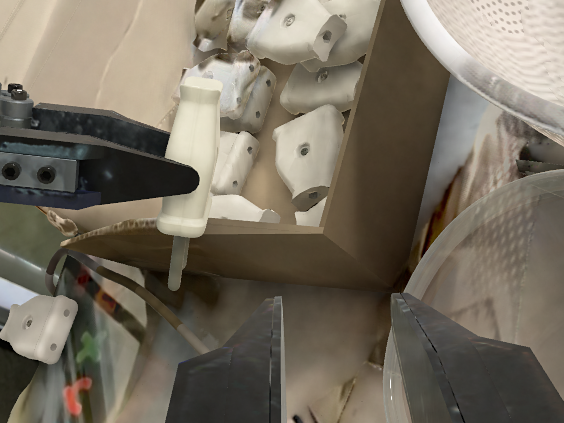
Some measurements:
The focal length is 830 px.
Find the depth of the stained white plastic bracket located at (282, 21). Use cm. Answer in a sentence. Answer: Its depth is about 39.6 cm.
I want to know how far the white plastic housing located at (192, 121) is from the camera. Use cm. Answer in a sentence. Answer: It's roughly 25.3 cm from the lens.
Estimate depth: the spot at (326, 406). Use cm. Tell me briefly. Answer: 34.8 cm.
